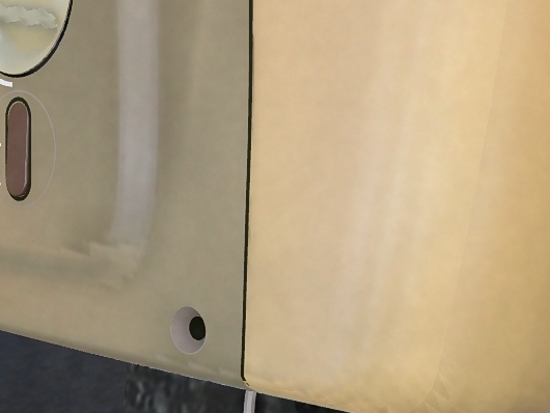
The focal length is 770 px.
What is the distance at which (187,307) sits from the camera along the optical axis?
228 millimetres

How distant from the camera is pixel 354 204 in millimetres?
195

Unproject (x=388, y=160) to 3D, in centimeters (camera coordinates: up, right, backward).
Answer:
(1.1, 2.8, -19.2)

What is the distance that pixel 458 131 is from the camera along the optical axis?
0.618ft

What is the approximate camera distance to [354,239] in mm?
195

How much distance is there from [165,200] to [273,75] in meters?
0.050

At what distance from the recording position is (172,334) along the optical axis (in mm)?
230

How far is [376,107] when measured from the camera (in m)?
0.193

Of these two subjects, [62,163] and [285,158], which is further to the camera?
[62,163]

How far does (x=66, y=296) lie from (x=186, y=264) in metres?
0.056

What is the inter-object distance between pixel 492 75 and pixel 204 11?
0.271 feet

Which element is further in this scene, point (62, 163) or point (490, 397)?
point (62, 163)

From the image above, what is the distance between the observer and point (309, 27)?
204 mm

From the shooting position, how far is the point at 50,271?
0.260m

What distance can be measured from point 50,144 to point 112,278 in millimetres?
47

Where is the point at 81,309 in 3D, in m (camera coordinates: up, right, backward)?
(-0.034, -0.063, -0.255)

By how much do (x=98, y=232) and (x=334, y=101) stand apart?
87 millimetres

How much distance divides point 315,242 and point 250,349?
37 millimetres

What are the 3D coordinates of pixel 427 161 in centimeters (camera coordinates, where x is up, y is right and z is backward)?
(1.1, 3.8, -18.9)

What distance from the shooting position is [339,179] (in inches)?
7.79
